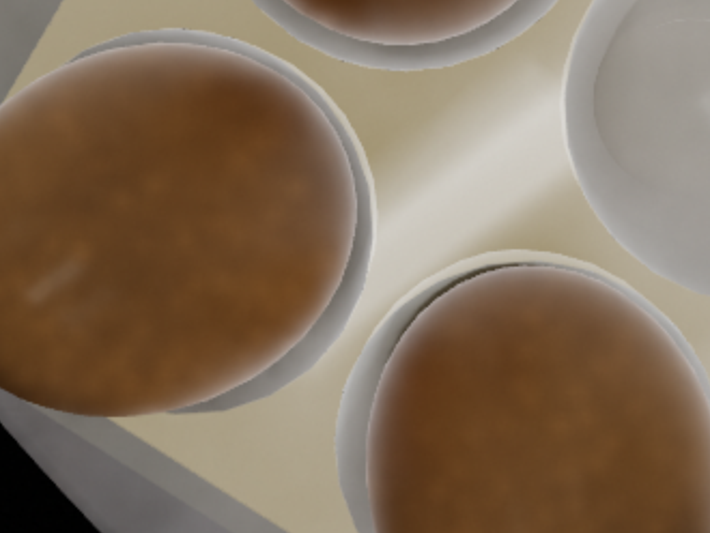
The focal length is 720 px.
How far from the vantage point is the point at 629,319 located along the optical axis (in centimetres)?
8.0

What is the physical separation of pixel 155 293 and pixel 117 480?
84 mm

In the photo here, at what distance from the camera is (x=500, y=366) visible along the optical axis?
73 millimetres

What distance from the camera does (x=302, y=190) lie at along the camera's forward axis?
76 mm

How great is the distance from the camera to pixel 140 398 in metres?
0.072

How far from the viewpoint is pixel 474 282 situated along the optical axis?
0.300ft

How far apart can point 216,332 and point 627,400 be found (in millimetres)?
39

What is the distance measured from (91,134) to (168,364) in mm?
21

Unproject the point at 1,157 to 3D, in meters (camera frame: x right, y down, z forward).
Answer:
(-0.029, -0.010, 0.064)

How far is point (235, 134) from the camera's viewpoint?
0.071 meters

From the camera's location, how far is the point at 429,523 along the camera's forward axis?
6.9 cm

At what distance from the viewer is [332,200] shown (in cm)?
8.2

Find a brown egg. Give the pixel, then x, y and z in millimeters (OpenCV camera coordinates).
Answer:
[523, 493], at (15, 19, 64)

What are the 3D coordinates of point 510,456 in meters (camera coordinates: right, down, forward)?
(0.014, 0.016, 0.066)
